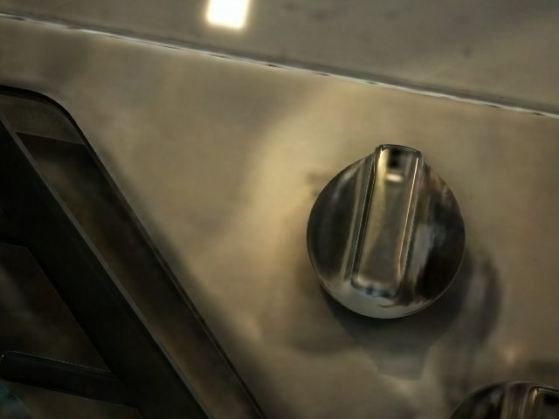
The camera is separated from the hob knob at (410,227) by 0.28m.
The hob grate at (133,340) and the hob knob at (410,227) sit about 0.08m from each other.
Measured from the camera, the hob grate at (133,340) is 0.29m away.
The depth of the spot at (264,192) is 0.34m.
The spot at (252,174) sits 0.34m from the camera.
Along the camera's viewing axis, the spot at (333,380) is 0.32m out.
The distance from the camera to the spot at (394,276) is 0.28m.
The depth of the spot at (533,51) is 0.34m.
